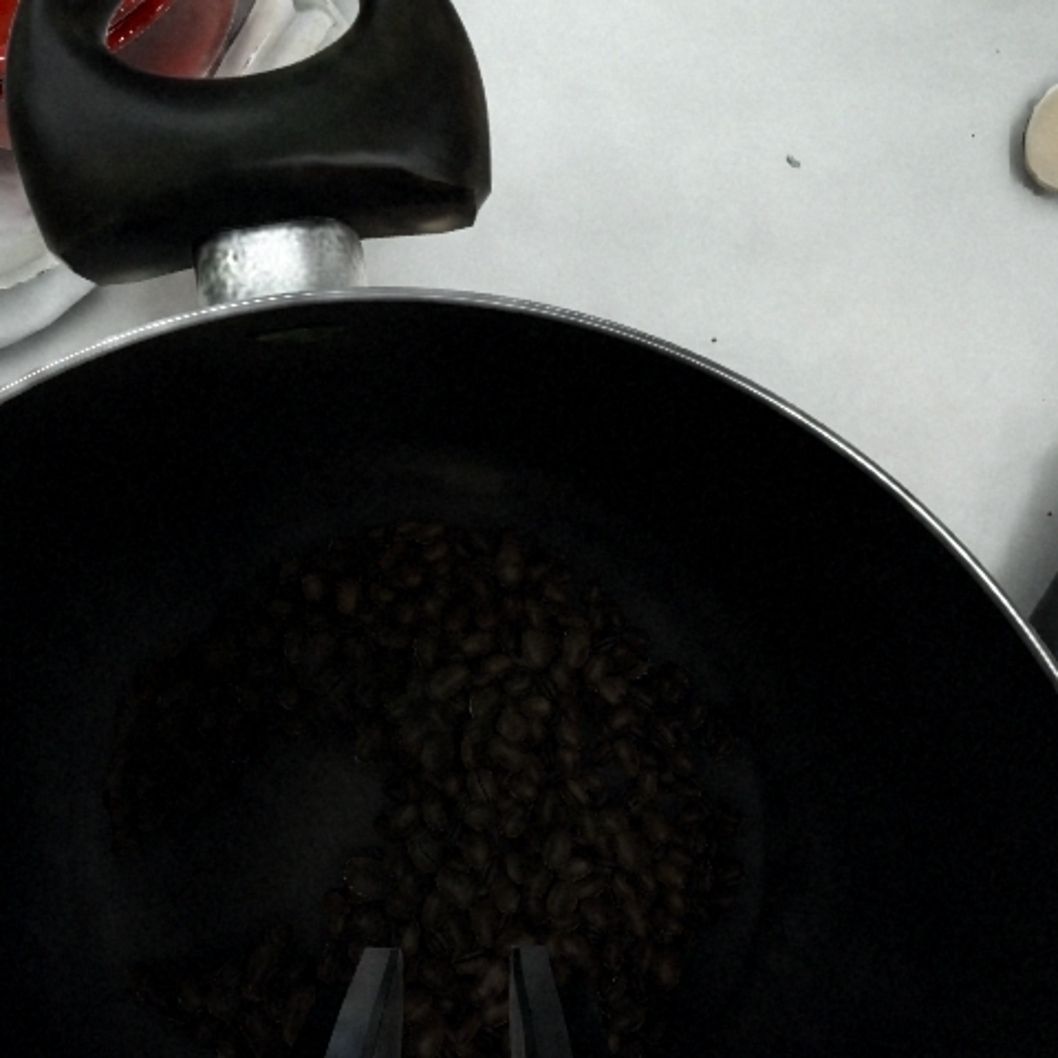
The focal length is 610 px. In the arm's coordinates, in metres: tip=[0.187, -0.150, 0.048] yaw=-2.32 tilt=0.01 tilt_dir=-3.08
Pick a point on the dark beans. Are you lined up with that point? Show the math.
Dark beans: pixel (474, 823)
Going straight down, the gripper lands at: (462, 822)
Offset right in the picture ≈ 0.004 m
Offset up in the picture ≈ 0.001 m
Picture right, in the arm's axes = (cos(yaw), sin(yaw)) = (cos(-2.32), sin(-2.32)) = (-0.681, -0.732)
Picture up, in the arm's axes = (-sin(yaw), cos(yaw)) = (0.732, -0.681)
Move = offset right · picture right + offset up · picture up = 0.004 · (-0.681, -0.732) + 0.001 · (0.732, -0.681) = (-0.002, -0.004) m
Target = tip + move = (0.187, -0.150) + (-0.002, -0.004) = (0.185, -0.154) m
Length of the move = √((-0.002)² + (-0.004)²) = 0.004 m
Lined up (within 0.02 m)? 0.004 < 0.02, so yes
